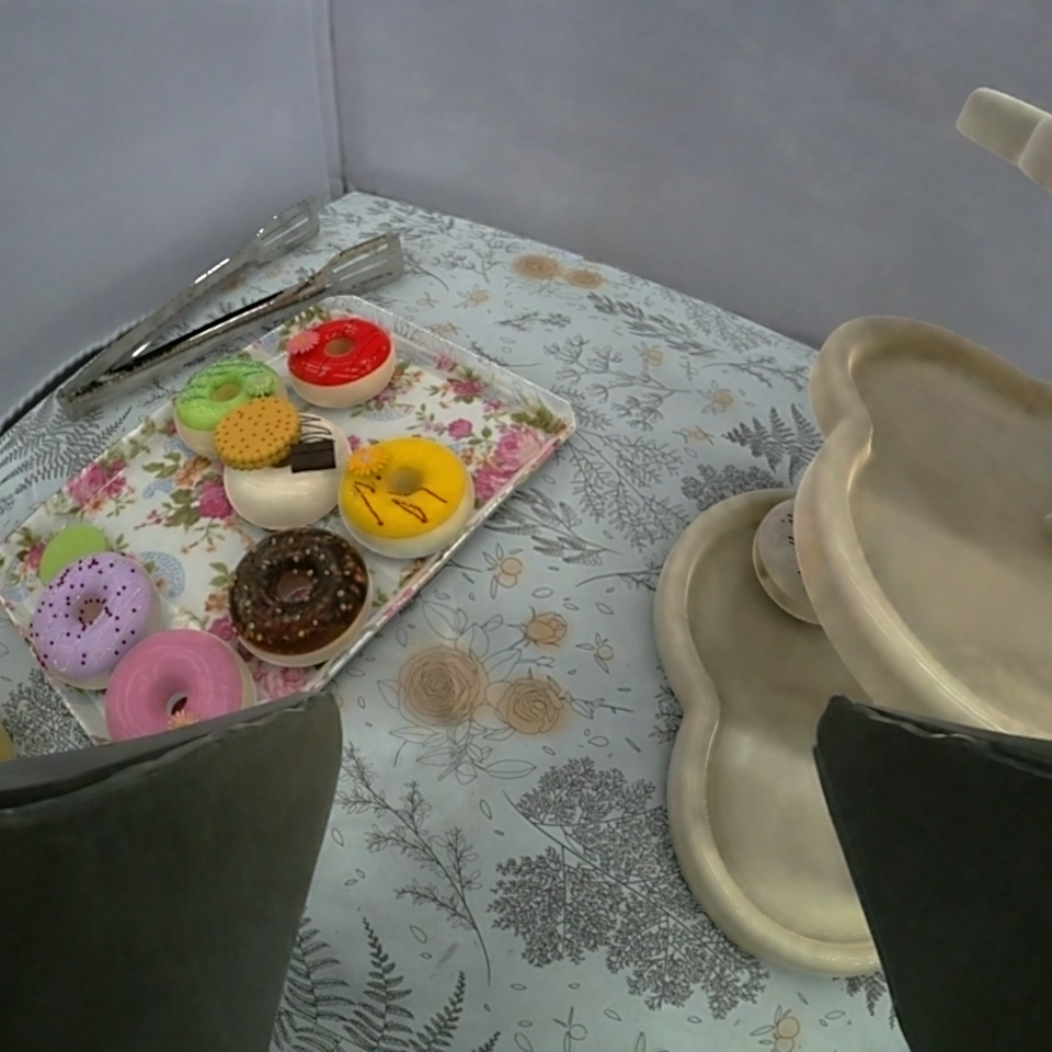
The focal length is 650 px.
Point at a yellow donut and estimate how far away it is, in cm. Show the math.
Location: (368, 493)
Opposite edges: (338, 497), (474, 497)
Size in the image = 474 − 338 = 136 px
Real size ≈ 6.7 cm
Distance from the camera = focal length × real size ÷ size in the image = 650 × 6.7 ÷ 136 = 32.0 cm
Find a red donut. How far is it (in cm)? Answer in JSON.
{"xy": [335, 361], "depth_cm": 36.0}
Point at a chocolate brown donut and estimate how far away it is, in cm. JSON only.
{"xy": [266, 576], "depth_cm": 27.4}
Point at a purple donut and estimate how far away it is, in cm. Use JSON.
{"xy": [101, 591], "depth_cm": 26.0}
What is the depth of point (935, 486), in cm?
19.5
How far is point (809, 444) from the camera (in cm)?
39.6
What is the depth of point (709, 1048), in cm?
19.2
